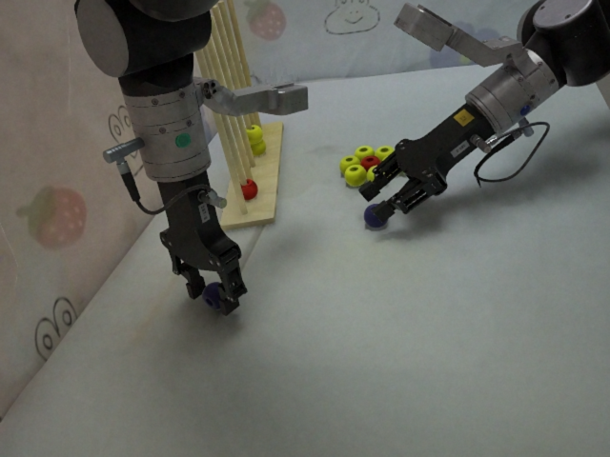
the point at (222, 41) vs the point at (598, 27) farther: The point at (222, 41)
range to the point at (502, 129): 56 cm
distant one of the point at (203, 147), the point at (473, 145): The point at (473, 145)
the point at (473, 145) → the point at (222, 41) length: 35 cm
